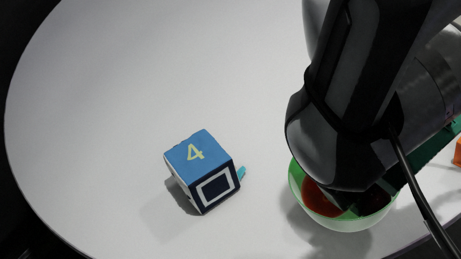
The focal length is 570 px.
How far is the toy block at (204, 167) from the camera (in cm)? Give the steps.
Physical size: about 10.9 cm
Endpoints: (185, 139), (226, 197)
Size in the image = sqrt((226 - 185)^2 + (197 - 139)^2) = 71 px
Distance = focal length * physical size / size in the image = 570 * 10.9 / 71 = 87.5 cm
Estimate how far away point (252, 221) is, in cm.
84.1
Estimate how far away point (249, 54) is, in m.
1.070
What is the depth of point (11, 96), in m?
1.129
